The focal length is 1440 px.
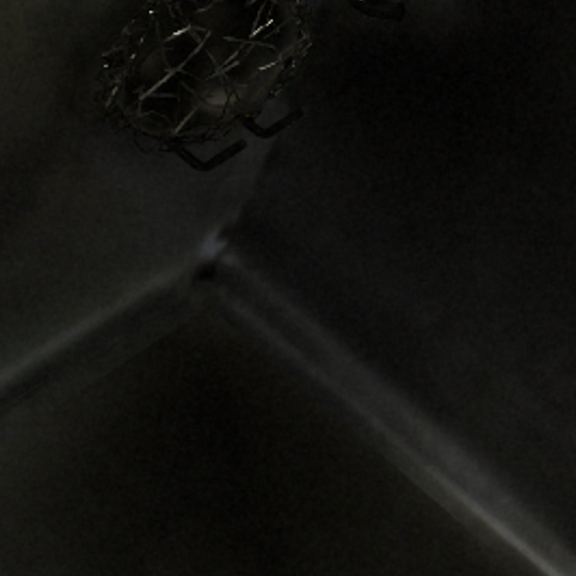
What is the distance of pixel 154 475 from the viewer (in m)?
0.51

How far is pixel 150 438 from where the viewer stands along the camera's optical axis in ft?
1.71

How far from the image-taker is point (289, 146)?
536mm

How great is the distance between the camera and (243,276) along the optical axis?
0.58 m

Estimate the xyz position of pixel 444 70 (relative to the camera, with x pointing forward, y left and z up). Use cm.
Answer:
(48.3, -5.2, 7.3)

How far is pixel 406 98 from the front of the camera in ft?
1.63

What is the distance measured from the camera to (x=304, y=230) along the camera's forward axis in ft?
1.80

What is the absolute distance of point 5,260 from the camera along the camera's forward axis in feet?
1.42

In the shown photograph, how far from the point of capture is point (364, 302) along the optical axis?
546 mm

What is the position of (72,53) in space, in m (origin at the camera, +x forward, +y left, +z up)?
(0.380, 0.058, 0.063)

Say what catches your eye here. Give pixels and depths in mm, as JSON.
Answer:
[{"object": "steel wool", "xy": [200, 70], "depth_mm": 364}]
